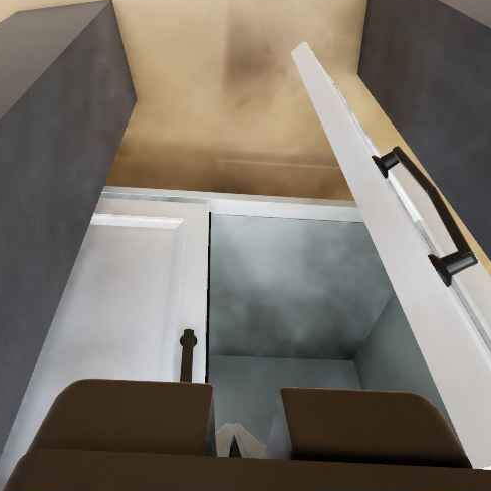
> Is the point at (355, 192) located on the left relative to the gripper in this image? Write 1 for yes and 0 for no.
0
> Am I, at my fingertips, closer than 670 millimeters to the point at (466, 109)? Write 1 for yes and 0 for no.
1
> Distance of the point at (355, 192) from the lens? I need it in millimetres.
229 millimeters.
> In this picture, the point at (30, 61) is left of the gripper or right?
Left.
> In the wrist camera, up or down from the end effector centerline, how far is the point at (355, 192)? I need it in millimetres.
Up by 62 millimeters.
